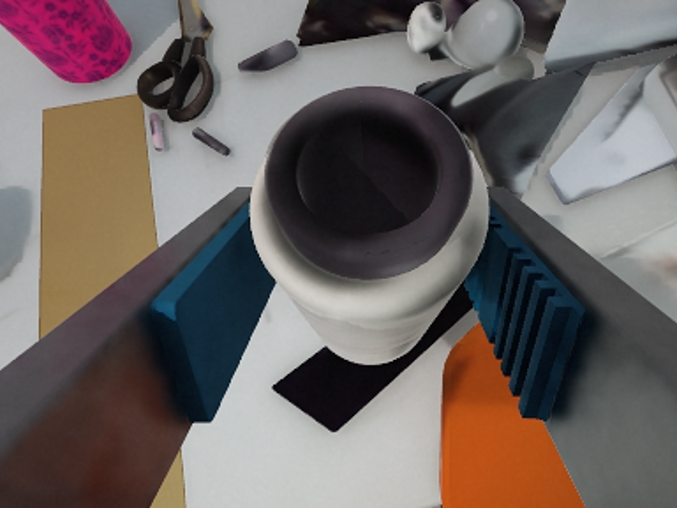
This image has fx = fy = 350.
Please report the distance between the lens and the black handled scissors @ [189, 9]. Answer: 42.1 centimeters
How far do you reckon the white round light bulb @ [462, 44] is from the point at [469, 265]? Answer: 36.6 centimeters
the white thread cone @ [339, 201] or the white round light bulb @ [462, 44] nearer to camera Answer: the white thread cone
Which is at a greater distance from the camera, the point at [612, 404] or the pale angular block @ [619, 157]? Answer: the pale angular block @ [619, 157]
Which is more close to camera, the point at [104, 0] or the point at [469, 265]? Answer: the point at [469, 265]
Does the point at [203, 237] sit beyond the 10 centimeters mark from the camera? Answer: no
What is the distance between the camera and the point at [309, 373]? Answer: 26.6 centimeters
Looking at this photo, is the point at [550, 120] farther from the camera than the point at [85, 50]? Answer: no
